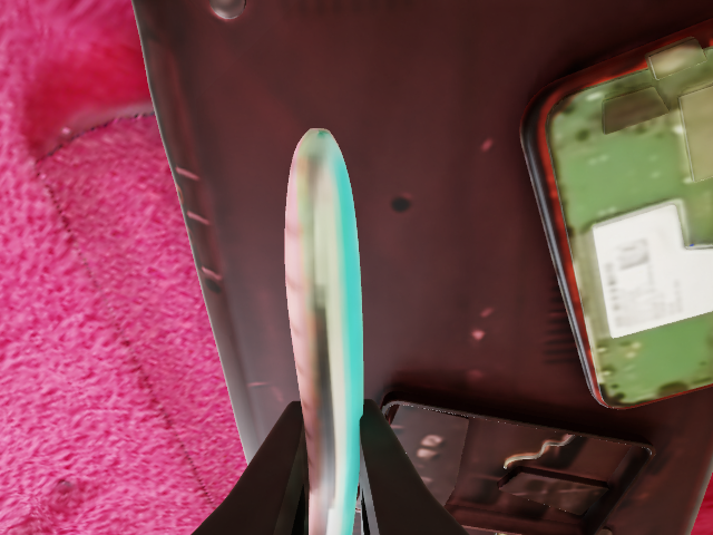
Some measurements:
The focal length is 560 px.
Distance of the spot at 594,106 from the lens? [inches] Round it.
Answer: 5
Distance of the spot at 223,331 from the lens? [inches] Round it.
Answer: 7
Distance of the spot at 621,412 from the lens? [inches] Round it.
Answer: 8
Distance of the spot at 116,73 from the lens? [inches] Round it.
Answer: 6
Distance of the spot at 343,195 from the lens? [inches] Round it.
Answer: 3
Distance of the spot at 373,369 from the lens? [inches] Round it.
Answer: 7
